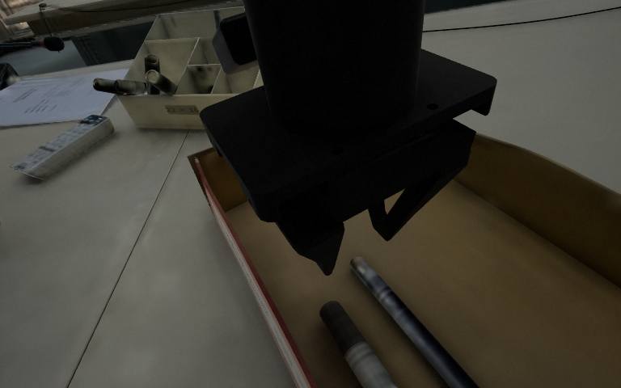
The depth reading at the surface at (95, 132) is 50.5 cm.
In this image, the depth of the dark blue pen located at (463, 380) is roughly 19.9 cm.
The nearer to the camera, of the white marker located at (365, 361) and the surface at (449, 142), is the surface at (449, 142).
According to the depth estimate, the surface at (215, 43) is 19.1 cm from the camera.
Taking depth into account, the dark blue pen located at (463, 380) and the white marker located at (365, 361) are 5.7 cm apart.
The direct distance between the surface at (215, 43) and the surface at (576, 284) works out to 29.2 cm.
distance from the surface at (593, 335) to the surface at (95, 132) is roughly 60.7 cm
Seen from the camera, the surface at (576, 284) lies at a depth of 24.4 cm.
